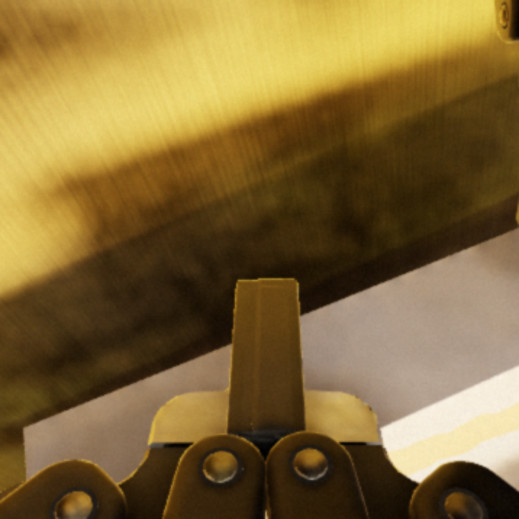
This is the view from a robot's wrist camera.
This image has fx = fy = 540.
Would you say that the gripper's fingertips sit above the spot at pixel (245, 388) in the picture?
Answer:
yes
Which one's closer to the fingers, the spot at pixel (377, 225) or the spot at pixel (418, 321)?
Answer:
spot at pixel (418, 321)
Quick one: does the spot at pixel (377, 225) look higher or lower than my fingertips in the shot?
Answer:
higher
